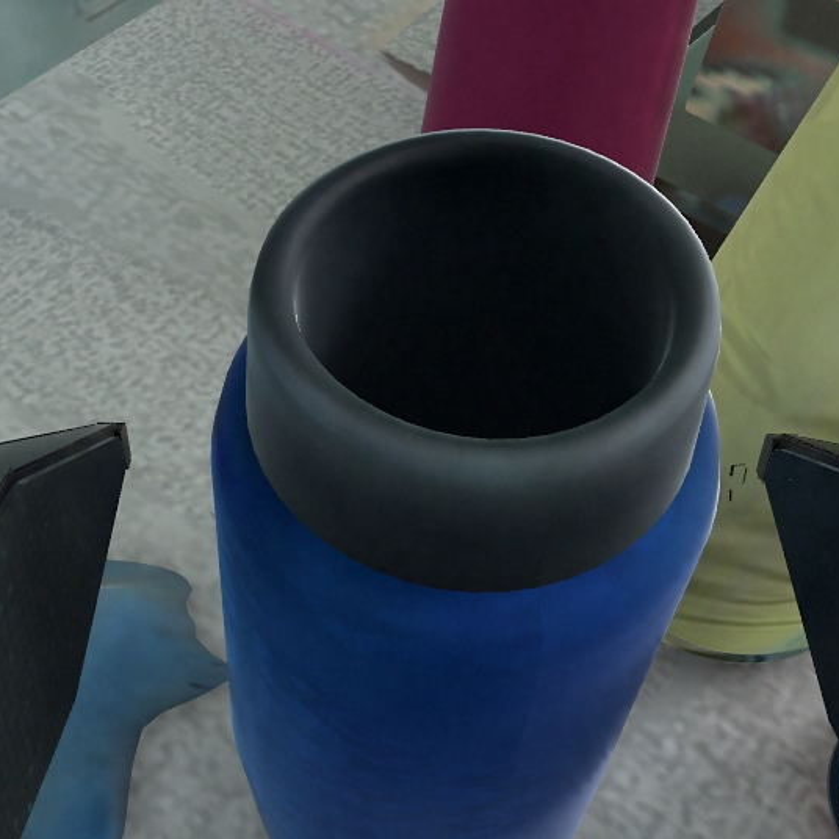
Compared with the jaws, the spot at pixel 460,88 is off to the right.
Compared with the jaws, the spot at pixel 669,0 is off to the right.
The side of the gripper that the spot at pixel 478,88 is on is the right.
